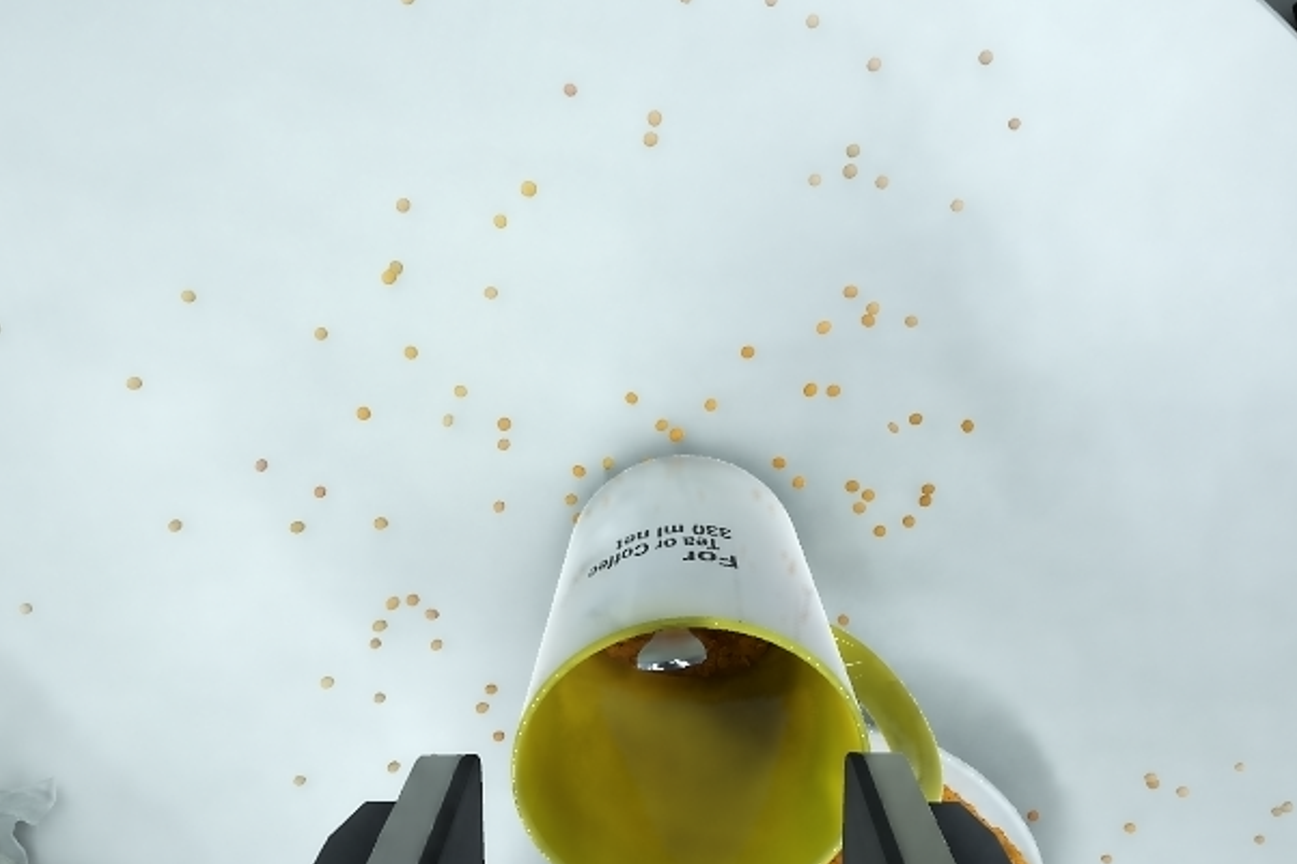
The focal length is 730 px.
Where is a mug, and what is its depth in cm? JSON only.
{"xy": [591, 778], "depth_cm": 20.0}
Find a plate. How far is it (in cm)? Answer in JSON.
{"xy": [1024, 843], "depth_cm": 26.9}
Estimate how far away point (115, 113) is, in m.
0.23
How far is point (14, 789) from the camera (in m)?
0.29
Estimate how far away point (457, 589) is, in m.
0.27
